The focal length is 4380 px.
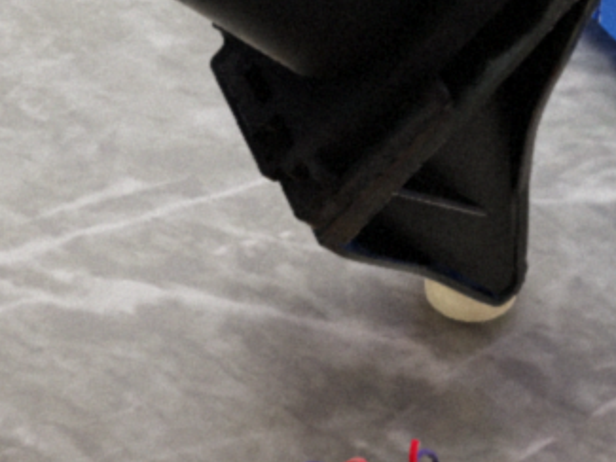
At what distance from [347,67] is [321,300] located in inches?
4.76

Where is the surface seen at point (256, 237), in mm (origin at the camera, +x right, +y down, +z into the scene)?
(-14, 2, 1205)

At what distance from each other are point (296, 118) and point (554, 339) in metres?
0.126

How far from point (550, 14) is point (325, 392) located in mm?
143

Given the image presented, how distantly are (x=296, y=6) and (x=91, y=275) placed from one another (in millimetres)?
156

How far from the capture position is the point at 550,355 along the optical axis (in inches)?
46.24

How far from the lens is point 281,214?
1.213 m

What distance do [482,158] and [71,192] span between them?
147 millimetres

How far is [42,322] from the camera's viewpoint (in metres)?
1.176

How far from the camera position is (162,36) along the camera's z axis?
126.9 centimetres

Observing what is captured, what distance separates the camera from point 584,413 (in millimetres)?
1158

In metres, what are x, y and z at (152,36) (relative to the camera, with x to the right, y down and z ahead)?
(-0.045, -0.056, 1.269)

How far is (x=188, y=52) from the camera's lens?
1.265 meters

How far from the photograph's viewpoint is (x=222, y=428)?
1.148m

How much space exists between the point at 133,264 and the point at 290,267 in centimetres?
4.3

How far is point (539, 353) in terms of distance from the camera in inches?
46.26

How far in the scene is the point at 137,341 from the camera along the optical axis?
1.172 m

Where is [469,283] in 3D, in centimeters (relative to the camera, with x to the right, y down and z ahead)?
(4.2, 1.4, 114.5)
